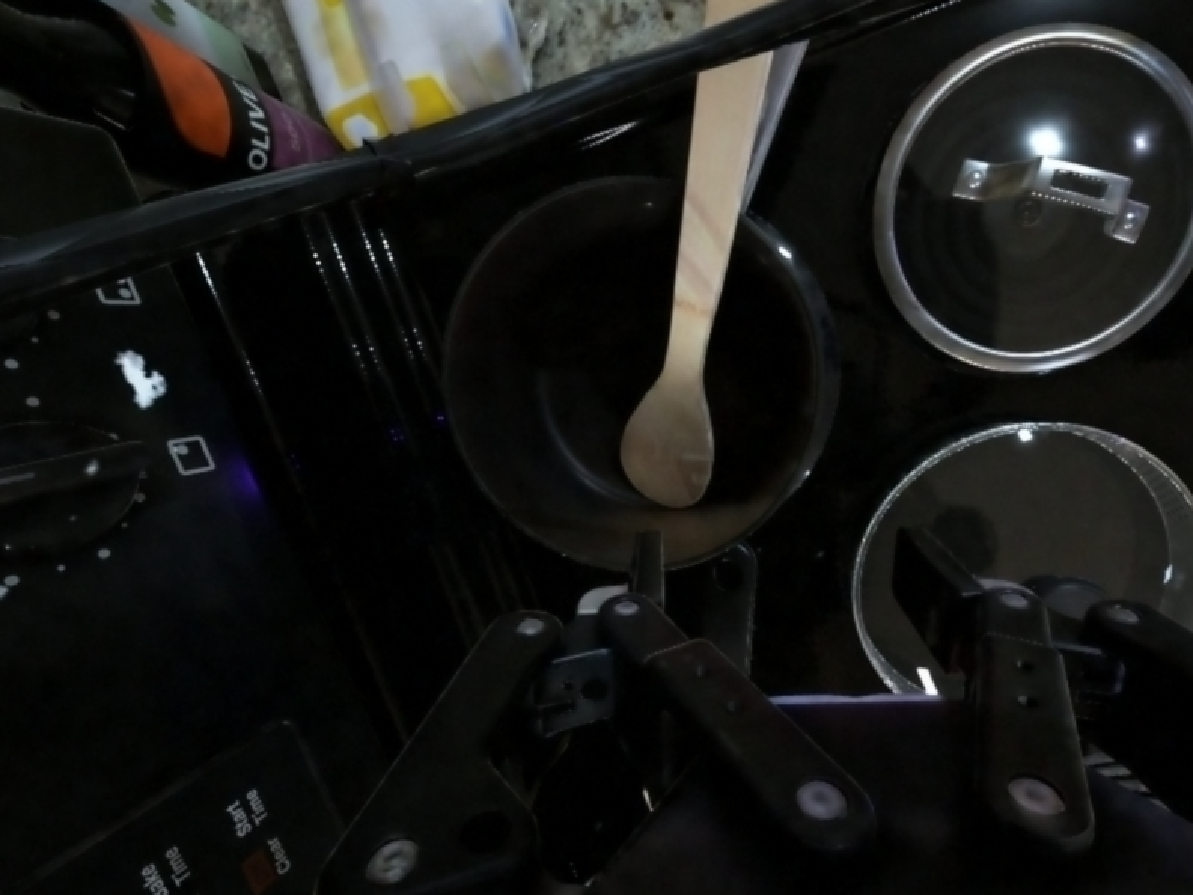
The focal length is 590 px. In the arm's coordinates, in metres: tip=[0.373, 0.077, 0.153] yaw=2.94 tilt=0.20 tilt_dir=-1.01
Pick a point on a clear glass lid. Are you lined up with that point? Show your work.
Clear glass lid: at (1046, 168)
Going straight down, the gripper lands at: (762, 448)
Gap right in the image ≈ 0.132 m
Gap up in the image ≈ 0.143 m
Image right, in the arm's axes = (cos(yaw), sin(yaw)) = (cos(2.94), sin(2.94)) = (-0.980, 0.200)
Image up, in the arm's axes = (-sin(yaw), cos(yaw)) = (-0.200, -0.980)
Move = gap right * image right + gap up * image up = 0.132 * (-0.980, 0.200) + 0.143 * (-0.200, -0.980) = (-0.158, -0.114) m
New position = tip + move = (0.373, 0.077) + (-0.158, -0.114) = (0.215, -0.037) m
Distance to move = sqrt((-0.158)^2 + (-0.114)^2) = 0.195 m
Lined up (within 0.02 m)? 0.195 >= 0.02, so no
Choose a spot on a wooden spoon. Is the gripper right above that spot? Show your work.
Wooden spoon: at (681, 430)
Going straight down, the gripper lands at: (762, 448)
Gap right in the image ≈ -0.047 m
Gap up in the image ≈ 0.016 m
Image right, in the arm's axes = (cos(yaw), sin(yaw)) = (cos(2.94), sin(2.94)) = (-0.980, 0.200)
Image up, in the arm's axes = (-sin(yaw), cos(yaw)) = (-0.200, -0.980)
Move = gap right * image right + gap up * image up = -0.047 * (-0.980, 0.200) + 0.016 * (-0.200, -0.980) = (0.043, -0.025) m
New position = tip + move = (0.373, 0.077) + (0.043, -0.025) = (0.416, 0.052) m
Distance to move = sqrt(0.043^2 + (-0.025)^2) = 0.050 m
Lined up (within 0.02 m)? 0.050 >= 0.02, so no
